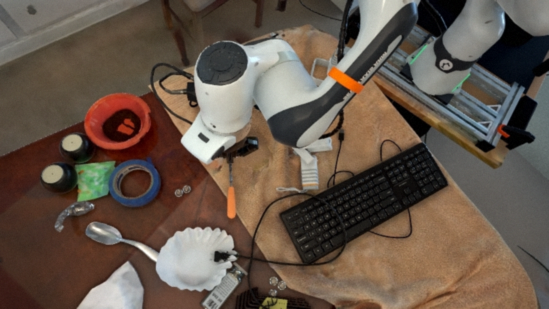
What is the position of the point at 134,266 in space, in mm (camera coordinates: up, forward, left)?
(-243, 676, 305)

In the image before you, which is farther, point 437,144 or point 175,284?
point 437,144

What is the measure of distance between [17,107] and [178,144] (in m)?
1.33

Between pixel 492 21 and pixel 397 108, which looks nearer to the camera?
pixel 492 21

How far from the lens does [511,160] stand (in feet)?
6.02

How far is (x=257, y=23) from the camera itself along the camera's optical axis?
1.92 m

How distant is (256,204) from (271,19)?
158.4 centimetres

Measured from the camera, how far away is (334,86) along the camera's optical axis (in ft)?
1.38

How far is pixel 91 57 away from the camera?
1.73 meters

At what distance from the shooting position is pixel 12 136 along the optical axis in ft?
4.98

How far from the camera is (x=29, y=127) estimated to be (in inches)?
60.83

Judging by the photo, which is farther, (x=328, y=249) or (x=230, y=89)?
(x=328, y=249)

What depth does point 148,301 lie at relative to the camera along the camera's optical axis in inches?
25.81

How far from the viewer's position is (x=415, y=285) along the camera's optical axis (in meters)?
0.72

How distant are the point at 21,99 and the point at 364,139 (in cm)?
172.8

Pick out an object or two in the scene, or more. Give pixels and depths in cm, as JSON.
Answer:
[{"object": "chair", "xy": [194, 10], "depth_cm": 139.6}, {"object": "white coffee filter", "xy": [184, 272], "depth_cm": 67.9}, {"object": "black keyboard", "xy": [388, 180], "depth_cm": 80.0}]

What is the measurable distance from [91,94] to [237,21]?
3.114 ft

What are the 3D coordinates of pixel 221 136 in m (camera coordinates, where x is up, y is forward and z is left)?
(0.030, 0.529, 0.089)
